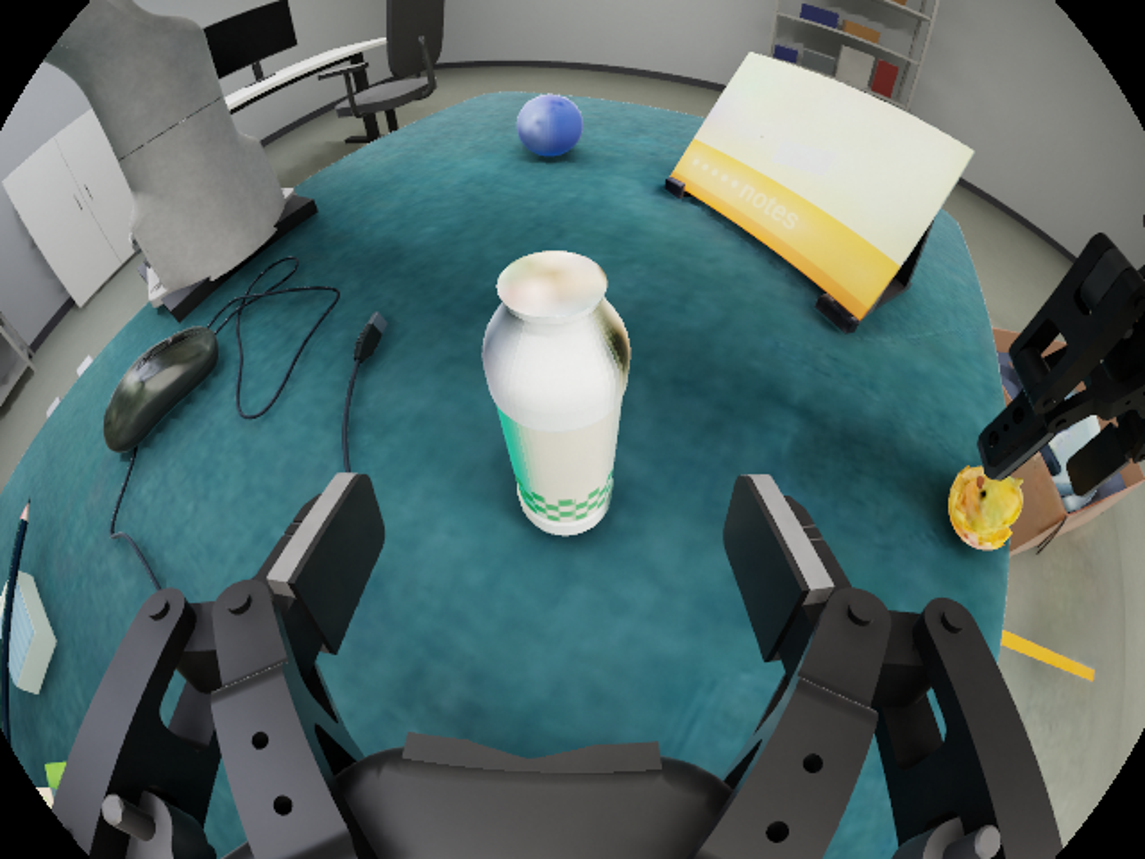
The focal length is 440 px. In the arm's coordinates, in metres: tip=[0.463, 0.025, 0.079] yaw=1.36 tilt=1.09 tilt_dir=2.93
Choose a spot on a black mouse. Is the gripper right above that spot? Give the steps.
Black mouse: pixel (192, 355)
Where the gripper would land: (560, 575)
Gap right in the image ≈ -0.244 m
Gap up in the image ≈ 0.114 m
Image right, in the arm's axes = (cos(yaw), sin(yaw)) = (cos(1.36), sin(1.36)) = (0.209, 0.978)
Image up, in the arm's axes = (-sin(yaw), cos(yaw)) = (-0.978, 0.209)
Move = gap right · image right + gap up · image up = -0.244 · (0.209, 0.978) + 0.114 · (-0.978, 0.209) = (-0.162, -0.215) m
New position = tip + move = (0.463, 0.025) + (-0.162, -0.215) = (0.301, -0.190) m
Distance to move = √((-0.162)² + (-0.215)²) = 0.269 m
Lined up (within 0.02 m)? 0.269 ≥ 0.02, so no
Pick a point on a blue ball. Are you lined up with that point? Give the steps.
Blue ball: pixel (541, 126)
Where the gripper would land: (560, 575)
Gap right in the image ≈ -0.022 m
Gap up in the image ≈ 0.376 m
Image right, in the arm's axes = (cos(yaw), sin(yaw)) = (cos(1.36), sin(1.36)) = (0.209, 0.978)
Image up, in the arm's axes = (-sin(yaw), cos(yaw)) = (-0.978, 0.209)
Move = gap right · image right + gap up · image up = -0.022 · (0.209, 0.978) + 0.376 · (-0.978, 0.209) = (-0.372, 0.057) m
New position = tip + move = (0.463, 0.025) + (-0.372, 0.057) = (0.091, 0.082) m
Distance to move = √((-0.372)² + 0.057²) = 0.376 m
Lined up (within 0.02 m)? 0.376 ≥ 0.02, so no
